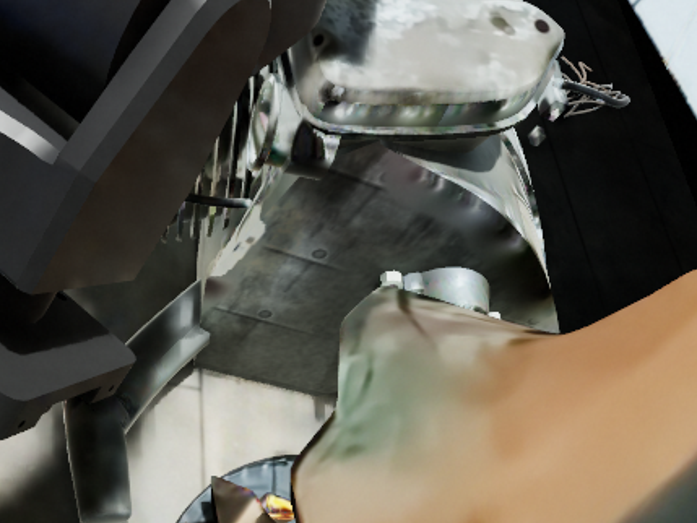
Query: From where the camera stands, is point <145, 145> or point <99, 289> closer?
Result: point <145, 145>
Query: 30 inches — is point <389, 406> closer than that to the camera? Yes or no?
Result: yes
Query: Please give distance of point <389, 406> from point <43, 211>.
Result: 9.4 inches
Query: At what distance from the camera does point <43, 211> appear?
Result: 6.2 inches
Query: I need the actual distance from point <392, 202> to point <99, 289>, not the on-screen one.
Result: 10.3 inches
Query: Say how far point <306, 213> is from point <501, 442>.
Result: 8.3 inches
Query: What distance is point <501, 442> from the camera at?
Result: 13.1 inches
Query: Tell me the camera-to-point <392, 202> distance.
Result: 19.4 inches
